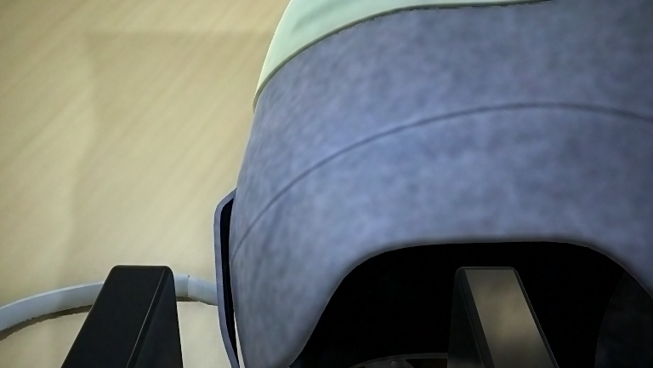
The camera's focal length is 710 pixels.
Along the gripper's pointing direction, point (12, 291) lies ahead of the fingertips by 5.2 cm.
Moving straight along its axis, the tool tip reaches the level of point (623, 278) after 2.3 cm.
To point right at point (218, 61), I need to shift 2.8 cm to the left and 0.6 cm up.
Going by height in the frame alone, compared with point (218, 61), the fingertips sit lower.
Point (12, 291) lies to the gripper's left.
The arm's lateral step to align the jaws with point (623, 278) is 5.0 cm to the right.
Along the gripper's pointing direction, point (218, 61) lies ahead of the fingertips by 11.3 cm.
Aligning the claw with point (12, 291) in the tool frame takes 6.5 cm to the left and 2.8 cm down.
